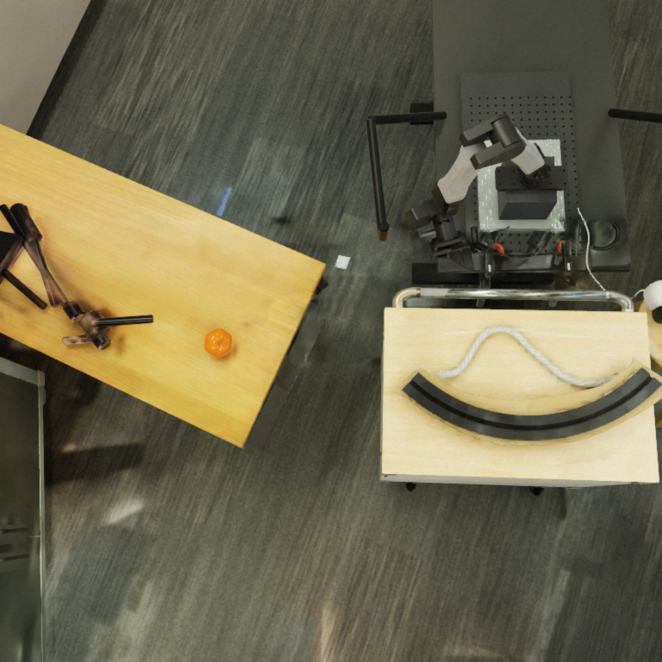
the white rope at (x=547, y=365) depth value ... 186 cm
front-most of the point at (x=279, y=274), the point at (x=426, y=212) ... The point at (x=426, y=212)
camera range to the black jointed equipment at (x=93, y=334) ... 208 cm
the orange tomato at (x=216, y=337) camera distance ... 204 cm
the point at (x=65, y=307) depth ... 212 cm
the point at (x=458, y=358) range from camera ... 189 cm
